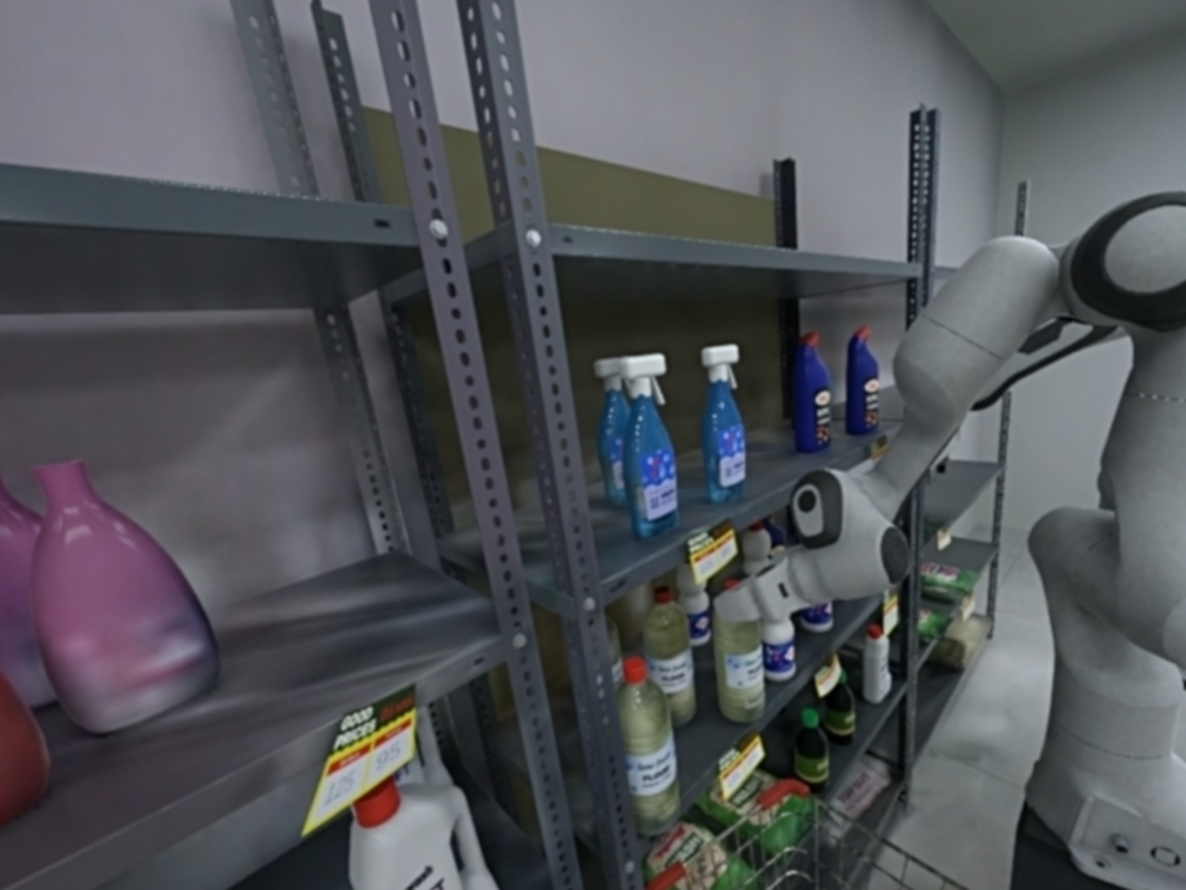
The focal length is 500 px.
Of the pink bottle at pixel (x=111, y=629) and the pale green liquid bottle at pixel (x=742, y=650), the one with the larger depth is the pale green liquid bottle.
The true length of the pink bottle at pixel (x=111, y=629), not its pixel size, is 8.6 in.
